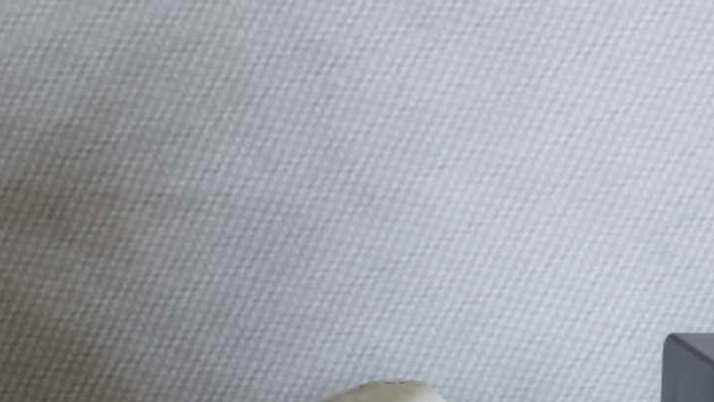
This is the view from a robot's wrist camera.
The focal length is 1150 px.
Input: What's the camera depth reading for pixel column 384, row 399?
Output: 120 millimeters
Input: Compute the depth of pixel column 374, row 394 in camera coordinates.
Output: 121 millimeters
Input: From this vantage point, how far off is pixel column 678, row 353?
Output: 123 millimeters
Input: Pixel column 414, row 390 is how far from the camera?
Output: 122 millimeters
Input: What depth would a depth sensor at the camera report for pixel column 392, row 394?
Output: 121 millimeters
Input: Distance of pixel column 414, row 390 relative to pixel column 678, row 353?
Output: 29 millimeters
